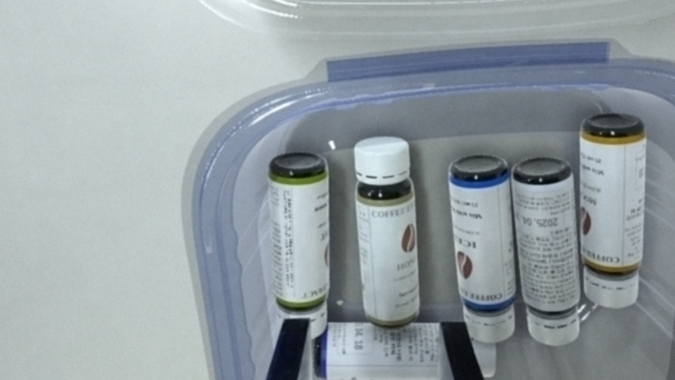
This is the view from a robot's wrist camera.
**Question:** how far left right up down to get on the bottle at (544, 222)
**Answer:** I'd say 6.5cm right and 0.5cm up.

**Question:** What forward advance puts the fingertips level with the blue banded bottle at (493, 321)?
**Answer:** 7.3cm or so.

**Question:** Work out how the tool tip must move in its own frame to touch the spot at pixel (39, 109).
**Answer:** The hand-frame displacement from the fingertips to the spot at pixel (39, 109) is 13.6cm left, 4.5cm up and 9.4cm forward.

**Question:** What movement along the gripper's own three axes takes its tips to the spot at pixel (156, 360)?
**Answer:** The spot at pixel (156, 360) is 10.3cm left, 7.8cm down and 9.8cm forward.

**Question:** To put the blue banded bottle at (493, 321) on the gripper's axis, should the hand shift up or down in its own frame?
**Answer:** For pointing at the blue banded bottle at (493, 321), the required vertical shift in the end effector's frame is down.

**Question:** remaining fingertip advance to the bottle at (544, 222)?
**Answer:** 7.0cm.

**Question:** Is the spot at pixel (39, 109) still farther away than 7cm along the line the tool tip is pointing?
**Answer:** yes

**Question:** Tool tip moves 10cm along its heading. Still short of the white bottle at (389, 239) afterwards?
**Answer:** no

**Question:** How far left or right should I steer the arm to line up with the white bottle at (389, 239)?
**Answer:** Looks like 0.6cm right.

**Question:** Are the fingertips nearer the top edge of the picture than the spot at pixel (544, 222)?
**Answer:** No.

